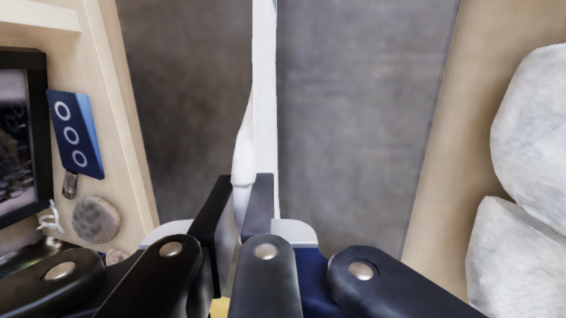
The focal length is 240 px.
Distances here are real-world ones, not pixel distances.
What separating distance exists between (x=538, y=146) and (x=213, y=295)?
176 millimetres

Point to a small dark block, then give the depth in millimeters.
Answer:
(70, 195), 290 millimeters

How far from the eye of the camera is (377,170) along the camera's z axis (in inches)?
7.16

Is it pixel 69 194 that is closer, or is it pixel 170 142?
pixel 170 142

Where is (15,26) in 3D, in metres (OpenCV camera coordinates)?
(-0.207, -0.103, 0.185)

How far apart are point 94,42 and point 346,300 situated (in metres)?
0.284

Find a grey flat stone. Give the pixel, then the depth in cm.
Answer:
(86, 213), 28.7 cm

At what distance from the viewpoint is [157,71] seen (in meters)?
0.205

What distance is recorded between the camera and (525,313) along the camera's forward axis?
15.5 cm

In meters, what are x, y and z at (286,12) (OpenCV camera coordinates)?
(0.002, -0.099, 0.163)

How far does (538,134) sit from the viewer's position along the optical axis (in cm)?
13.2

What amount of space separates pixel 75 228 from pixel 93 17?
249 mm

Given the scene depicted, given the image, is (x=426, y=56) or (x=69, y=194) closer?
(x=426, y=56)

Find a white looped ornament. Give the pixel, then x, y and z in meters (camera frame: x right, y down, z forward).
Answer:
[52, 203], at (-0.297, 0.057, 0.307)

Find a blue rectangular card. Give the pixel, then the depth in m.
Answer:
[86,146], 0.260 m

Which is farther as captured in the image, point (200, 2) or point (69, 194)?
point (69, 194)

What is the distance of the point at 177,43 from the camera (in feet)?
0.629

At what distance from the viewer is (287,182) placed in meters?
0.207

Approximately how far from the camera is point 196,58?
0.628 ft

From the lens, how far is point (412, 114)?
0.163 m

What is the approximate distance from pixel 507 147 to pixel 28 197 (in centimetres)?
46.0
